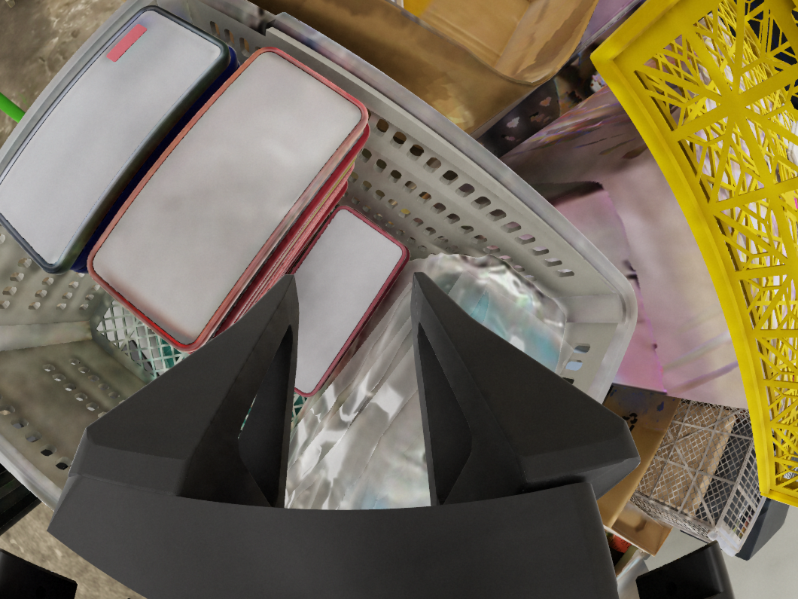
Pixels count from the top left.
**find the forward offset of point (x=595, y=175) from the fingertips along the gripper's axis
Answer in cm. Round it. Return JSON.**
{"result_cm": 14}

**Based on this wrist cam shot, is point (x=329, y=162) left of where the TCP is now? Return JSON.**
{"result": true}

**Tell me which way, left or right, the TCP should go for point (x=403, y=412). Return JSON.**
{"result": "right"}

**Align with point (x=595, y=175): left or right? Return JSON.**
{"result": "right"}

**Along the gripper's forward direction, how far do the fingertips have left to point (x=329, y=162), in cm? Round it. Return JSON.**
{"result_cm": 10}

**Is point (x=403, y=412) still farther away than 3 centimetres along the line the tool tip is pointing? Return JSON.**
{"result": true}

